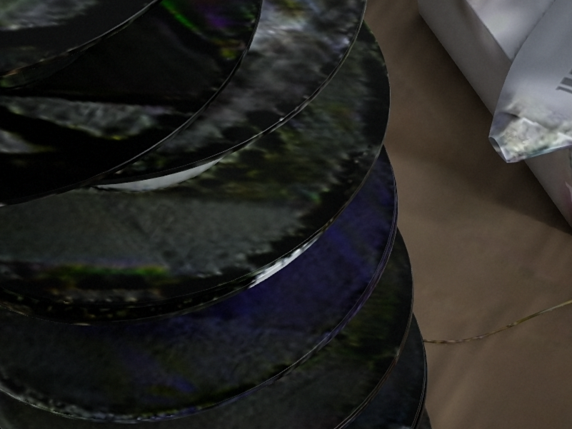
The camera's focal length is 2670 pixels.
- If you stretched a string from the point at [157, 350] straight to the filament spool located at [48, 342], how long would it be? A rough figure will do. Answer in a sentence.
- That's roughly 5 centimeters.
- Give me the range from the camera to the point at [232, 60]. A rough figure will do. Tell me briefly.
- About 101 centimeters.
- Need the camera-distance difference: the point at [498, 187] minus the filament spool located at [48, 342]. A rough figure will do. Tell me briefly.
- 30 centimeters.
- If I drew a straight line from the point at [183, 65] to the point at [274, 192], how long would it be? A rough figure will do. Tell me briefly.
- Best guess: 7 centimeters.
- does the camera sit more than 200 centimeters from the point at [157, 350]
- No.
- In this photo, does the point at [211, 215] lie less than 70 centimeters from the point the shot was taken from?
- No.
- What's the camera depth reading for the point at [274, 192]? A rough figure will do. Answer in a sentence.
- It's about 106 centimeters away.
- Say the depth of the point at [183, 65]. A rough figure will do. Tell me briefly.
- Approximately 101 centimeters.
